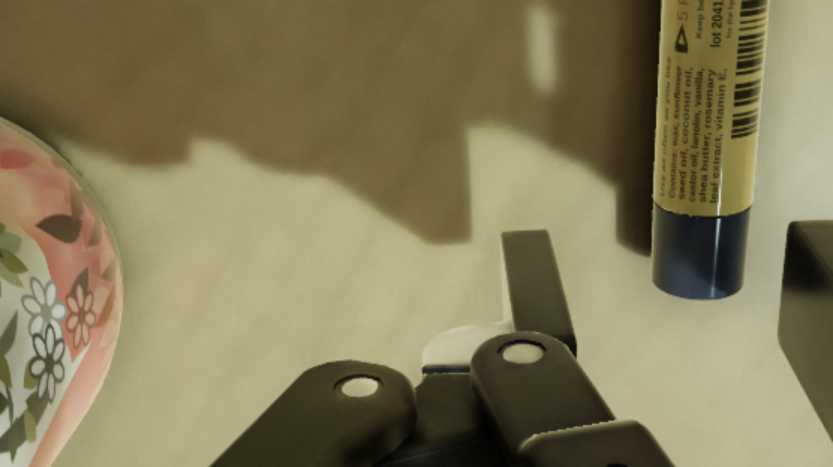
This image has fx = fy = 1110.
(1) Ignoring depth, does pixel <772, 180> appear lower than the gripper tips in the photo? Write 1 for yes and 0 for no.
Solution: 0.
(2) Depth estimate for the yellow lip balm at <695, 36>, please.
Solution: Roughly 164 mm.
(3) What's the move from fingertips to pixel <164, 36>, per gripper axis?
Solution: Left 79 mm; up 33 mm; forward 23 mm.
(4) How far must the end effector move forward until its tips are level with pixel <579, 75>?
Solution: Roughly 22 mm.
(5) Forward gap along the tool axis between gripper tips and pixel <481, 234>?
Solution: Roughly 22 mm.
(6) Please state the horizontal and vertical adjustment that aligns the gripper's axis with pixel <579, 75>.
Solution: Left 12 mm; up 27 mm.
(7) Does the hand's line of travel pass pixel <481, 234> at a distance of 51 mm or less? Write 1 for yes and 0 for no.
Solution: 1
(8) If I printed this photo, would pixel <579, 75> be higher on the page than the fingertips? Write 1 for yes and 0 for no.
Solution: 1.
